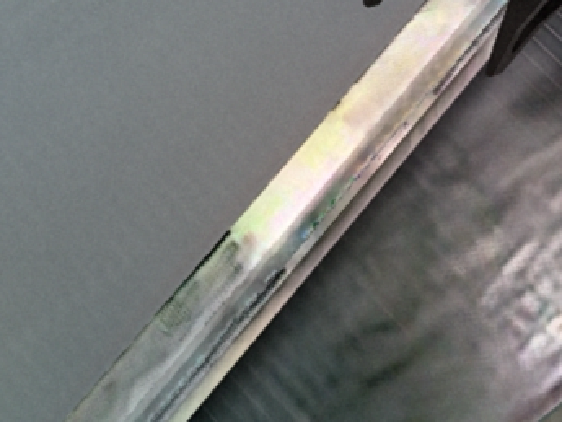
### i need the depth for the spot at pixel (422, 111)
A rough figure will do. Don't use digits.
one hundred twenty centimetres

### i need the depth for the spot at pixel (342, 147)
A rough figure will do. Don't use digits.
one hundred nineteen centimetres

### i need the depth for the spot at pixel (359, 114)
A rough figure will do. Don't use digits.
one hundred twenty centimetres

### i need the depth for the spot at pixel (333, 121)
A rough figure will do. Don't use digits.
one hundred twenty centimetres

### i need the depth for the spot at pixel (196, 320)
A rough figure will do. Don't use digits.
one hundred fifteen centimetres

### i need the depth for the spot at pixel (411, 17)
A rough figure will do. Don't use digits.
one hundred twenty-three centimetres

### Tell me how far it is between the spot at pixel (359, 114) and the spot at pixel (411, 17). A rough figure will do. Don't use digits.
six centimetres

